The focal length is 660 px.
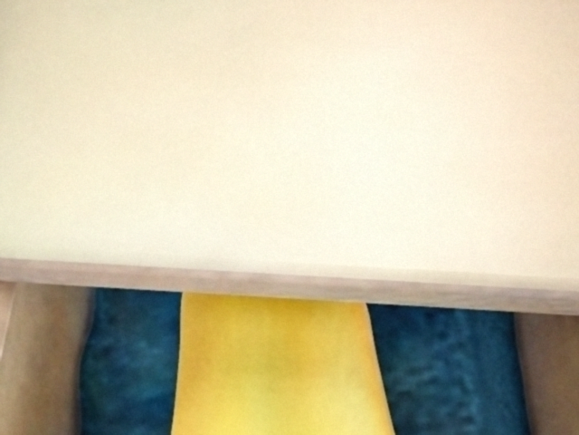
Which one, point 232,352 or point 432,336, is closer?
point 232,352

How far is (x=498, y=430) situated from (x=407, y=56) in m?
0.081

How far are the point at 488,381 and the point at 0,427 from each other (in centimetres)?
9.8

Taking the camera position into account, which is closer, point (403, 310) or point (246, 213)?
point (246, 213)

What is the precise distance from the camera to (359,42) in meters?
0.120

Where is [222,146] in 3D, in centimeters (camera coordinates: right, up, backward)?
(-1.1, 1.2, -10.9)

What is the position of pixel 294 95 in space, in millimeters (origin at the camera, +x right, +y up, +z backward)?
(1, 21, -114)

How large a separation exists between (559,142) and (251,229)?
0.053m

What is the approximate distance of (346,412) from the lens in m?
0.108

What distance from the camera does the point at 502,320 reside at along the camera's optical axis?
0.499ft

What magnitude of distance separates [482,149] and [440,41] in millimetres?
24

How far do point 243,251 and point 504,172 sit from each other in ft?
0.144

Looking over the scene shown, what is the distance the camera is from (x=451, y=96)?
11.4 cm

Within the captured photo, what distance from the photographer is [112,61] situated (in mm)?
118

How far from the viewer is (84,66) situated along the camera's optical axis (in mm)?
118

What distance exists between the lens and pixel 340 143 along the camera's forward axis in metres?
0.110

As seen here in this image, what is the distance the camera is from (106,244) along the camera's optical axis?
0.101 metres

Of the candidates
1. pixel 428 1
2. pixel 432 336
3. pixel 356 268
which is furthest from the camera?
pixel 432 336

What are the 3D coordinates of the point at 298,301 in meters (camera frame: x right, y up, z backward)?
(0.002, -0.015, -0.118)

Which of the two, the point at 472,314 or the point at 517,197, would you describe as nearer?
the point at 517,197

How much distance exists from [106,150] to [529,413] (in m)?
0.104

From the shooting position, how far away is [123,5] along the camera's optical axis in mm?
125

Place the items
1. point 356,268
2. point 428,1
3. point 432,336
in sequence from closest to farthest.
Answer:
point 356,268 < point 428,1 < point 432,336
